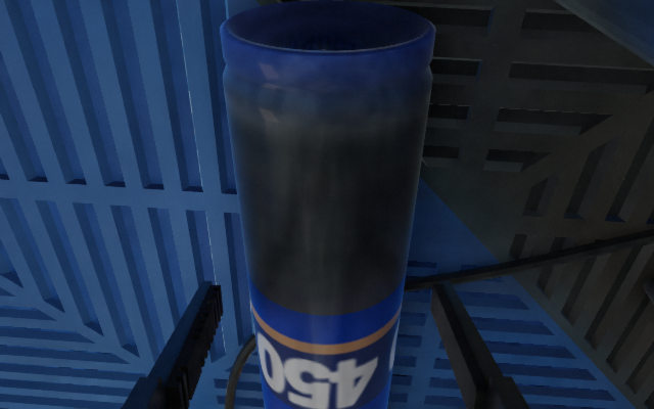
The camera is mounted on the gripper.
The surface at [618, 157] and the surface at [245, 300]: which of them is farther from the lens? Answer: I'd go with the surface at [245, 300].
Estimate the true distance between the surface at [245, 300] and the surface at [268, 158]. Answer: Close to 13.7 centimetres.
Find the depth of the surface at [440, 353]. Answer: Roughly 25.0 centimetres from the viewpoint.
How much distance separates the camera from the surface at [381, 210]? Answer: 13.2 centimetres, roughly.
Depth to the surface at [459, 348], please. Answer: The camera is 13.8 centimetres from the surface at [459, 348].
